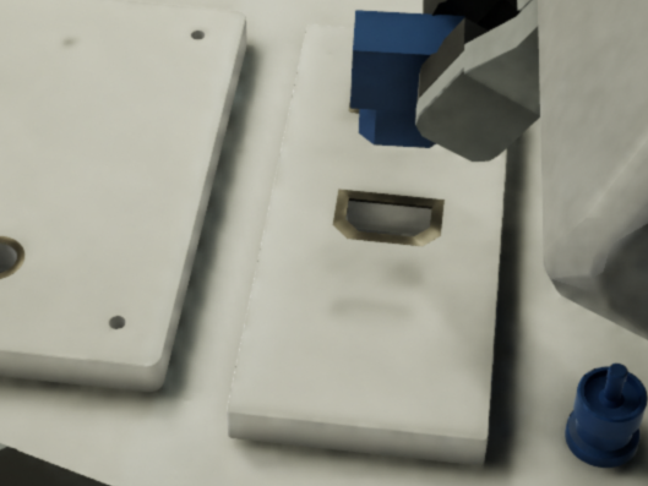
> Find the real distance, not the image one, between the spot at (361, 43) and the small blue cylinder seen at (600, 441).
Roughly 8.8 cm.
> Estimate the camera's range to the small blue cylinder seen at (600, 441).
Roughly 29.9 cm.
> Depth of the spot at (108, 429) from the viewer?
Roughly 30.8 cm.
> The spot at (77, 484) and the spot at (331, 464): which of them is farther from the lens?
The spot at (331, 464).
